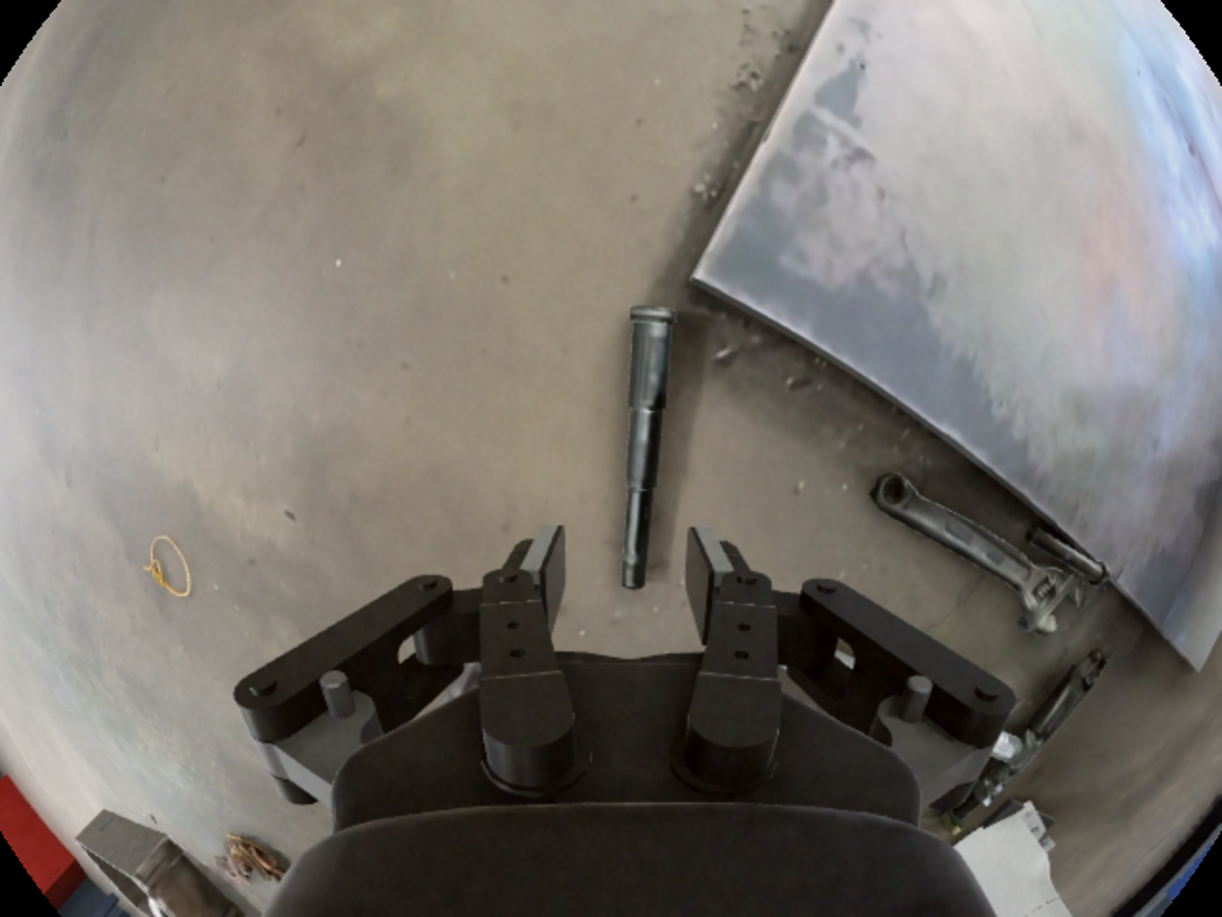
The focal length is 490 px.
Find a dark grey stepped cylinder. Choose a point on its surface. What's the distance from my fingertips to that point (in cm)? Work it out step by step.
Where the fingertips would meet: pixel (625, 561), depth ≈ 15.2 cm
Dark grey stepped cylinder: pixel (648, 331), depth ≈ 24.7 cm
Forward = object depth - fingertip depth = 24.7 - 15.2 = 9.5 cm
Right of the fingertips ≈ 1.4 cm
Down from the fingertips ≈ -9.7 cm
Total distance = √(forward² + right² + down²) = √(9.5² + 1.4² + (-9.7)²) = 13.6 cm
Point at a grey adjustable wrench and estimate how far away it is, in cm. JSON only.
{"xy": [1020, 572], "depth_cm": 28.2}
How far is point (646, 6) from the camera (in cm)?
22.5
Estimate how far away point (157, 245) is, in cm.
26.3
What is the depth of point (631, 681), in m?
0.08
